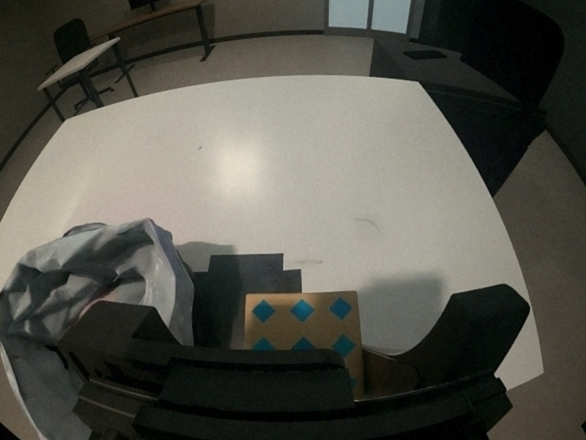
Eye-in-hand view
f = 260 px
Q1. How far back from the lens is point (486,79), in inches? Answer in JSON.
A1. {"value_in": 33.3}

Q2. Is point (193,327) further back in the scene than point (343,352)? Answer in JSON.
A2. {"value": true}

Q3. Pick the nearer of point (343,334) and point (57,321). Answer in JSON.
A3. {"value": "point (343,334)"}

